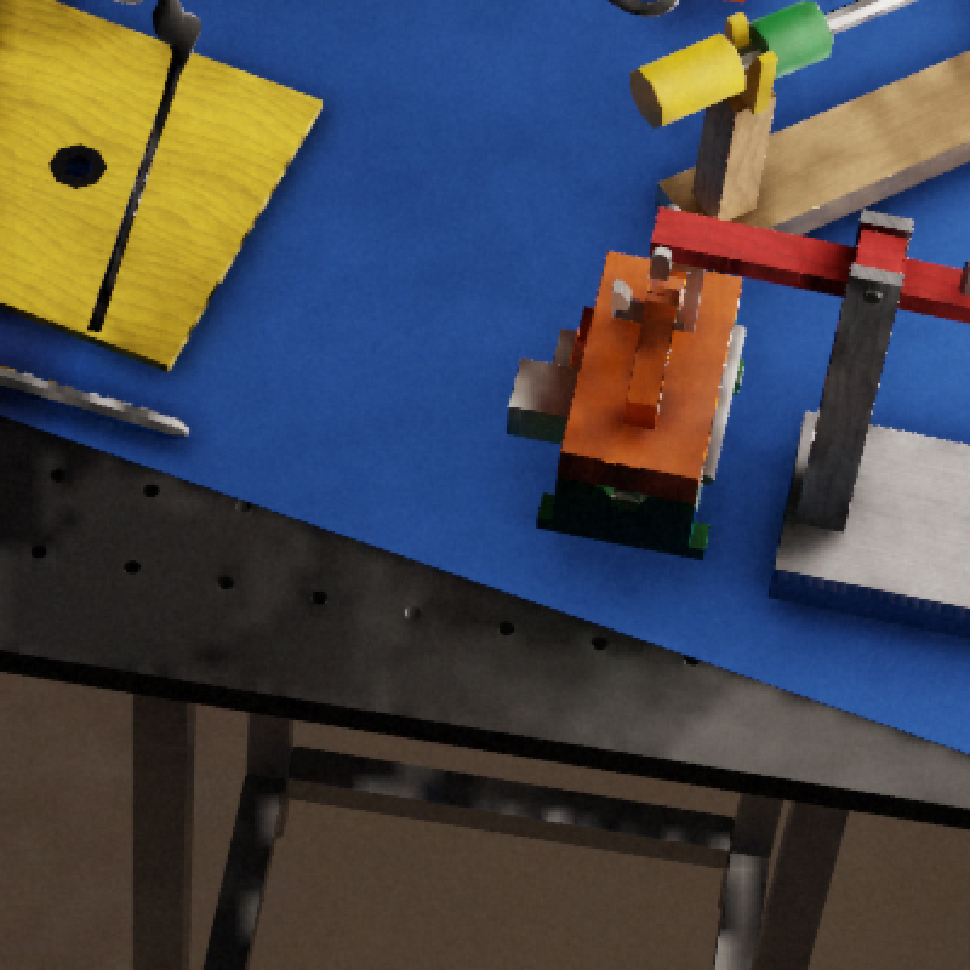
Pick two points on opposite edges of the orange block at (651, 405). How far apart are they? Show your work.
Actual size: about 6.8 cm
Endpoints: (516, 377), (727, 421)
Size in the image = sqrt((727 - 516)^2 + (421 - 377)^2) = 216 px
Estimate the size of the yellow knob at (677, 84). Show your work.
Actual size: about 3.6 cm
Endpoints: (635, 103), (739, 58)
Size in the image = sqrt((739 - 635)^2 + (103 - 58)^2) = 113 px
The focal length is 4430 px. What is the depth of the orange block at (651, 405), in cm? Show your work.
Depth = focal length * actual size / size in the image = 4430 * 6.8 / 216 = 139.5 cm
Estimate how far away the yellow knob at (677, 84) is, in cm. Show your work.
Depth = focal length * actual size / size in the image = 4430 * 3.6 / 113 = 141.1 cm
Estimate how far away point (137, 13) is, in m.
1.534
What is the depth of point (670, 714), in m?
1.399
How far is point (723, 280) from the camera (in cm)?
140.8
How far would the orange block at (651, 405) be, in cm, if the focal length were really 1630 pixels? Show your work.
Depth = focal length * actual size / size in the image = 1630 * 6.8 / 216 = 51.3 cm
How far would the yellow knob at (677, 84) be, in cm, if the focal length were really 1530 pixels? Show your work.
Depth = focal length * actual size / size in the image = 1530 * 3.6 / 113 = 48.7 cm
